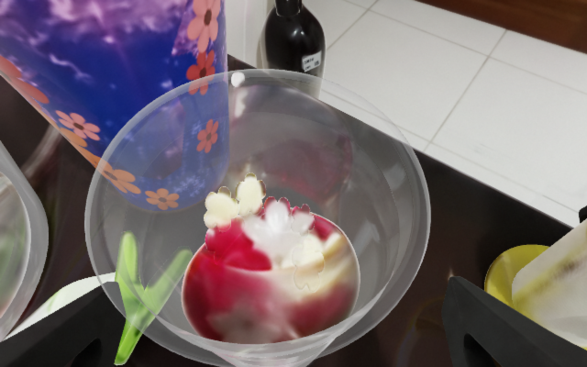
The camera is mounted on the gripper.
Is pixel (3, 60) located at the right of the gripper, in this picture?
Nope
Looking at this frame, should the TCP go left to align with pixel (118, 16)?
Yep
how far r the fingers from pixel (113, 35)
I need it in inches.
The gap is 3.2 in.
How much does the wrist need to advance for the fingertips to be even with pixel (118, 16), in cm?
That'd be 2.3 cm.
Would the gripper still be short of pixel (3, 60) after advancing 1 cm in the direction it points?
Yep
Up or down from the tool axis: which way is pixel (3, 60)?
Move the gripper up.
